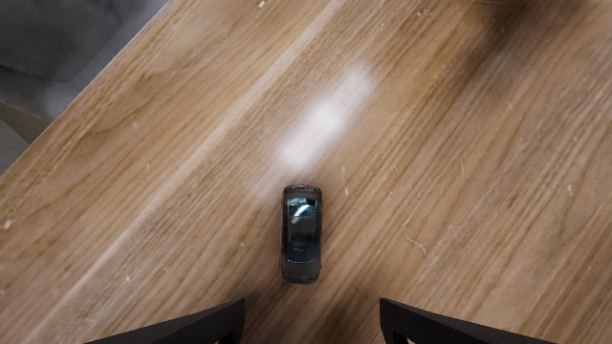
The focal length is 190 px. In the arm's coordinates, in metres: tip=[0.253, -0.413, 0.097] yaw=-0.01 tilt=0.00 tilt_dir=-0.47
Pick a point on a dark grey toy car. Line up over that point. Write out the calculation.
Dark grey toy car: pixel (301, 271)
Spot straight below the gripper: (310, 274)
Gap right in the picture ≈ -0.006 m
Gap up in the picture ≈ 0.002 m
Picture right, in the arm's axes = (cos(yaw), sin(yaw)) = (cos(-0.01), sin(-0.01)) = (1.000, -0.010)
Picture up, in the arm's axes = (-sin(yaw), cos(yaw)) = (0.010, 1.000)
Move = gap right × picture right + gap up × picture up = -0.006 × (1.000, -0.010) + 0.002 × (0.010, 1.000) = (-0.006, 0.002) m
New position = tip + move = (0.253, -0.413) + (-0.006, 0.002) = (0.247, -0.411) m
Distance to move = √((-0.006)² + 0.002²) = 0.006 m
Lined up before the move (within 0.02 m)? 0.006 < 0.02, so yes
